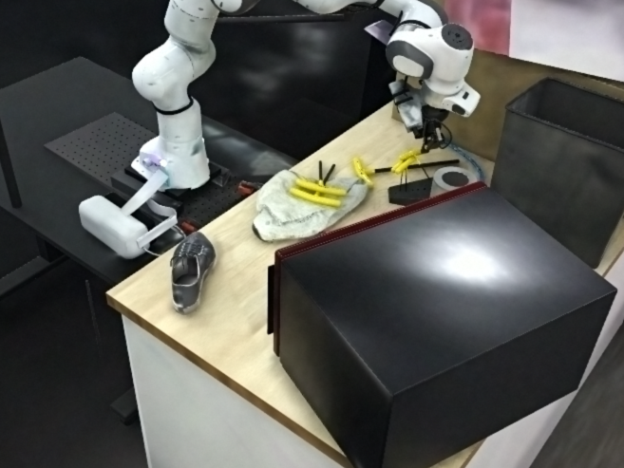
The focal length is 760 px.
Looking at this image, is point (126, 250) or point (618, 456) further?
point (618, 456)

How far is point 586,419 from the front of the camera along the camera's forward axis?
247.0cm

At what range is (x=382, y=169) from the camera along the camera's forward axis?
78.73 inches

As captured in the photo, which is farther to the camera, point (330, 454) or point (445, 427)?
point (330, 454)

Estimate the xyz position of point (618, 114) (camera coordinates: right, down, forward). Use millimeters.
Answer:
(708, -276, 1743)

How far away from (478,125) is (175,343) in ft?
3.363

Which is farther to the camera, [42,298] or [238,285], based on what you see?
[42,298]

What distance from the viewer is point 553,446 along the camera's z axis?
2.382m

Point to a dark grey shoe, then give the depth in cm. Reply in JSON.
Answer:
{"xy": [186, 261], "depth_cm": 161.9}

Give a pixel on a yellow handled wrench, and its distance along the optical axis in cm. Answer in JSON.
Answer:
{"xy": [318, 186], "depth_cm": 186.5}

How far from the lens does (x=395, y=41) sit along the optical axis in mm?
1591

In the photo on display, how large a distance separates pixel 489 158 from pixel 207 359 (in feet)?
3.321

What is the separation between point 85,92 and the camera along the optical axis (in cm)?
252.7

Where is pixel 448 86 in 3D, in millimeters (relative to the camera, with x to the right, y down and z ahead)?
(294, -316, 1623)

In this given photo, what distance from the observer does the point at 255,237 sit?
1782 millimetres

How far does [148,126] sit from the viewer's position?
2377mm

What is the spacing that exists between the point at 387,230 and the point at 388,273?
11.8cm

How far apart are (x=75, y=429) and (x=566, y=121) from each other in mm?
1709

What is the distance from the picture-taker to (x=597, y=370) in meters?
2.632
